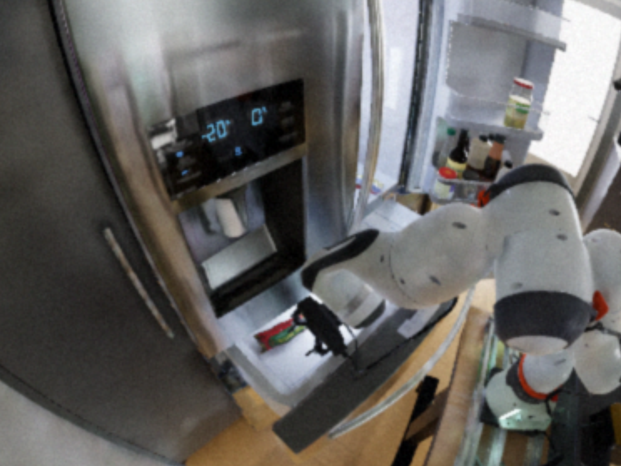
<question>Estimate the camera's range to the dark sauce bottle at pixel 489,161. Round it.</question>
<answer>About 90 centimetres.</answer>
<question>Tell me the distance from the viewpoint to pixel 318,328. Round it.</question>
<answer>About 67 centimetres.</answer>
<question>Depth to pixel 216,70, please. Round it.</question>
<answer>About 35 centimetres.</answer>
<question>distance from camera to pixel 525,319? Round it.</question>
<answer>About 24 centimetres.</answer>
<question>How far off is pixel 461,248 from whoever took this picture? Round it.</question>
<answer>About 30 centimetres.</answer>
